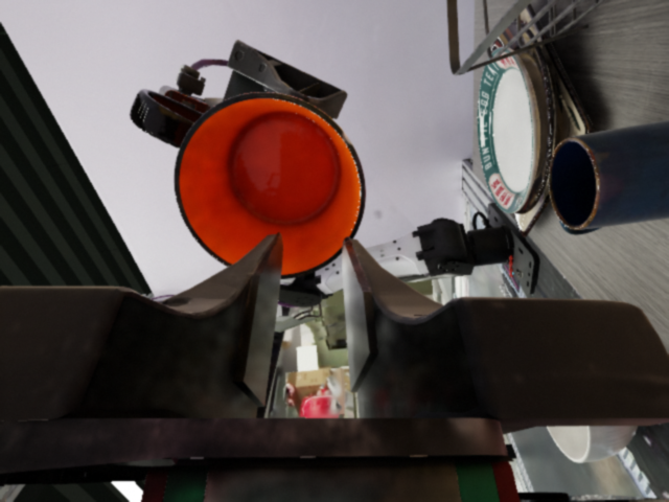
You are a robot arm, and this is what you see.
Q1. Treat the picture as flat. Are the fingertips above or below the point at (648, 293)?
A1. The fingertips appear above the point at (648, 293) in the picture.

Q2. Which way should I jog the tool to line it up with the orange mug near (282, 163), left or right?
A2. Confirmed: left.

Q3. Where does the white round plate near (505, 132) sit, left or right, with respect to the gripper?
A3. From what I can see, right.

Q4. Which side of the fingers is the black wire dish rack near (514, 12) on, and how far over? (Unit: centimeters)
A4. Should be 12.5 cm to the right.

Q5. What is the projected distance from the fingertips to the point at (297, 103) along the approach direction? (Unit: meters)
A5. I'd say 0.053 m.

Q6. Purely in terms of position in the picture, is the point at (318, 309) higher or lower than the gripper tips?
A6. The point at (318, 309) is lower in the picture.

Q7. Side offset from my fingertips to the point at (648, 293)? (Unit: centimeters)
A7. I'd say 27.7 cm to the right.

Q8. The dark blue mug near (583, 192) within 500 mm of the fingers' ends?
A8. Yes

